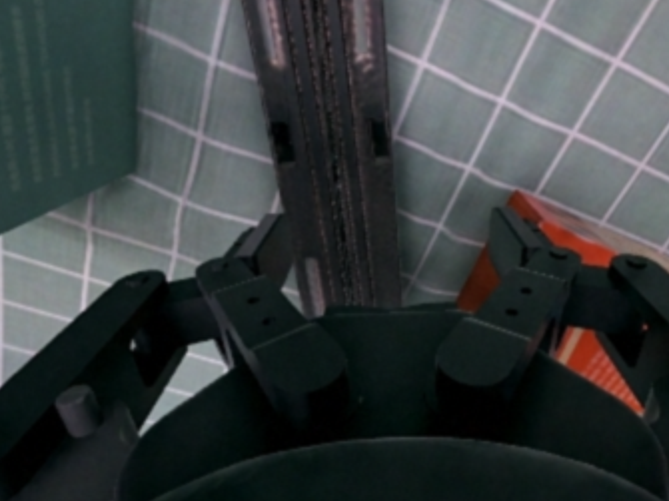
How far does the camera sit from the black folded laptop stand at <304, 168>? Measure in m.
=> 0.205 metres
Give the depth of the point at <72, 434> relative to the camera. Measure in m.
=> 0.078 metres
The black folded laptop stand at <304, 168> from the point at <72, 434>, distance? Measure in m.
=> 0.150 metres
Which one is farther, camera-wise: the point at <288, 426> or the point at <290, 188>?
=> The point at <290, 188>
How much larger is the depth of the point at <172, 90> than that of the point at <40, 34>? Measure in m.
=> 0.054 metres
